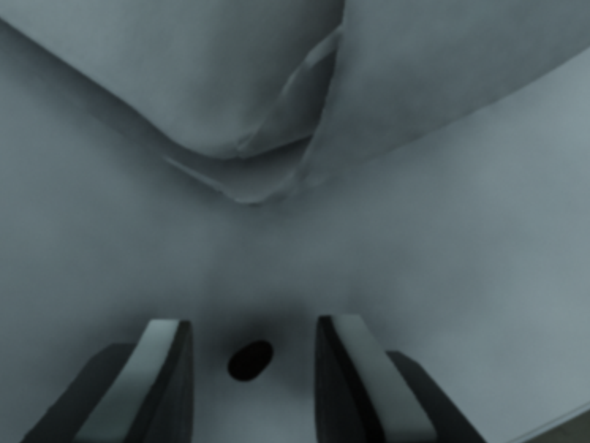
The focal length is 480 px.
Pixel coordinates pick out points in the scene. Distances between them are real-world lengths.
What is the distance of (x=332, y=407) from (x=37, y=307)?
0.187ft

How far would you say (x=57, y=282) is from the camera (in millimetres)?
85

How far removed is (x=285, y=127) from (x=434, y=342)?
0.054 meters

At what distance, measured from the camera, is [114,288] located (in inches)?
3.37

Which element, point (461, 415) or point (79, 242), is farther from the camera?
point (79, 242)

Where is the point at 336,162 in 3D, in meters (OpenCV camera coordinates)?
(0.004, -0.006, 0.052)

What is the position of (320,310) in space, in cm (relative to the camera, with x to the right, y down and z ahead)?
(0.4, 1.6, 9.0)

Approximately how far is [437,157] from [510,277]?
0.085 ft

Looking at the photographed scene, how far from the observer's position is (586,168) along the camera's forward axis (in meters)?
0.091

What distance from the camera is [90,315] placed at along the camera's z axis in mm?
86

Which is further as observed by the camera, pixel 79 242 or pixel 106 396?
pixel 79 242

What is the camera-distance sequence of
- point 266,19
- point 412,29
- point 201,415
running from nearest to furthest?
point 412,29
point 266,19
point 201,415

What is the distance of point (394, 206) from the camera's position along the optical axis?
0.290ft

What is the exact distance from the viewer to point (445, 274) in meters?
0.091

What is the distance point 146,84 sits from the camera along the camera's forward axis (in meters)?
0.065

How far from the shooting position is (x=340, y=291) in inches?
3.54
